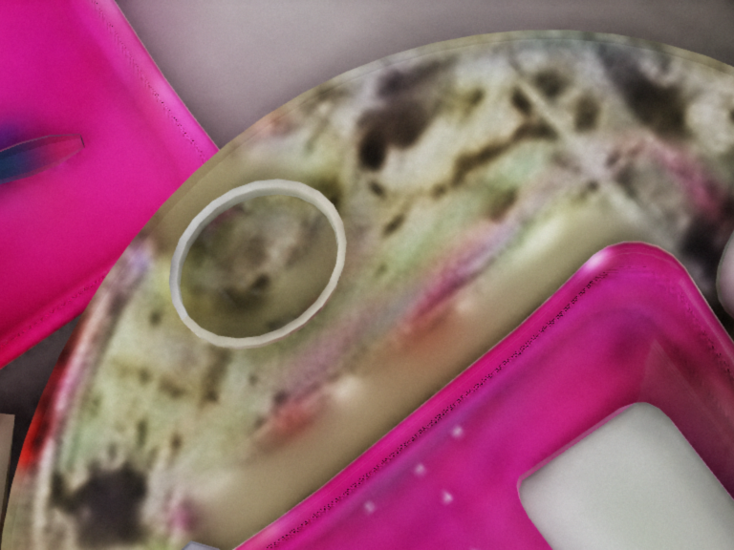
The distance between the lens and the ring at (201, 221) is 24.4 inches.
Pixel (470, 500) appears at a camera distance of 24.7 inches.
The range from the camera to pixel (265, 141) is 25.1 inches.
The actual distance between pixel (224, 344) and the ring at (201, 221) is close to 0.9 inches.
